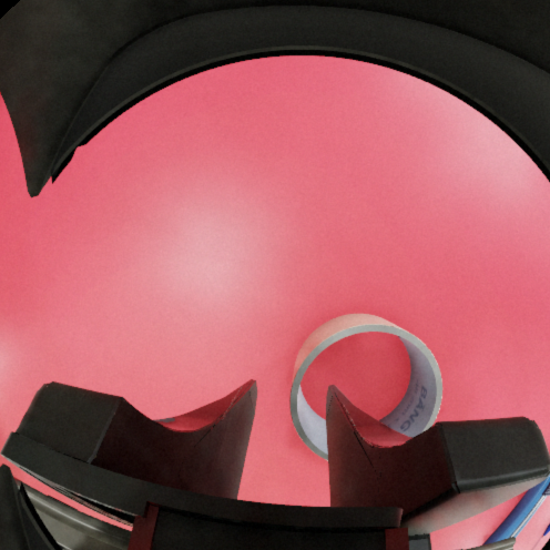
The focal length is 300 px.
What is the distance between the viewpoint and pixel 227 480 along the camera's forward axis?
0.289ft

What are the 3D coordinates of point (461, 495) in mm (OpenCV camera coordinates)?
(23, 26, 23)

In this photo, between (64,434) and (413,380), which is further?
(413,380)

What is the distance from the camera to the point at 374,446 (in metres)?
0.055

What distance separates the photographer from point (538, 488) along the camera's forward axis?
0.146 metres

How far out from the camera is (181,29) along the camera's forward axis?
0.015 metres

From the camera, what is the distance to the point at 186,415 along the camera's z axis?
0.082 meters

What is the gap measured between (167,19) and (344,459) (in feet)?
0.355

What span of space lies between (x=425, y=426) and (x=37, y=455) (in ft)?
0.567

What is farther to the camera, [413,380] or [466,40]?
[413,380]

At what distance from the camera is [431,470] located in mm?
29

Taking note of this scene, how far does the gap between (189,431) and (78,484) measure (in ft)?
0.124

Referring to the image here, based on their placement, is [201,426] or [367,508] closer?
[367,508]

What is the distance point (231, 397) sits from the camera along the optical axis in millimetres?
106

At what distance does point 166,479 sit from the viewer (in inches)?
1.83

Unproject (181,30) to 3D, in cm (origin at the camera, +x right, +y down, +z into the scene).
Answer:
(-0.6, -1.7, 1.5)
